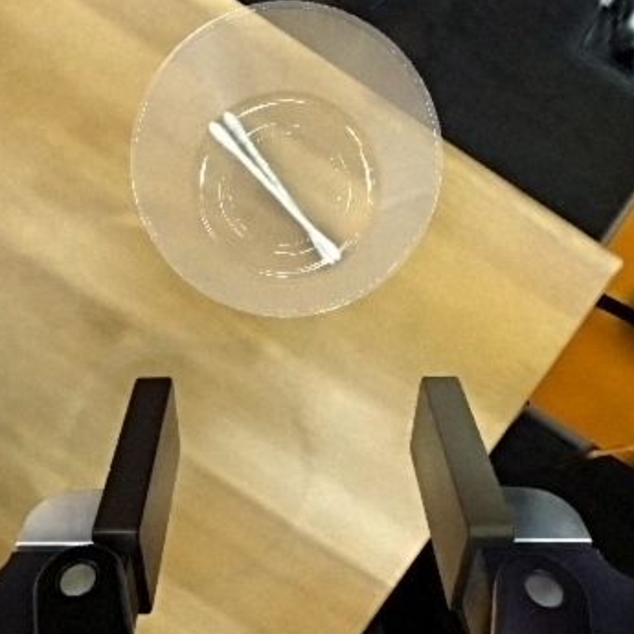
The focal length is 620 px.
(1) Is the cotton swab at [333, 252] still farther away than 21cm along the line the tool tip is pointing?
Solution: no
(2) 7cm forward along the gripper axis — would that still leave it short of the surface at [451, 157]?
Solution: yes
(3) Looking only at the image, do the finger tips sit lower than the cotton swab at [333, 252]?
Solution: yes
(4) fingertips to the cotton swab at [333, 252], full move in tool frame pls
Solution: right: 2.1cm, then down: 3.1cm, then forward: 13.0cm
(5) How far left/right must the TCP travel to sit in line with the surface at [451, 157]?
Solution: right: 7.3cm
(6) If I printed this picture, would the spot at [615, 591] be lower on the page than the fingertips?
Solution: yes
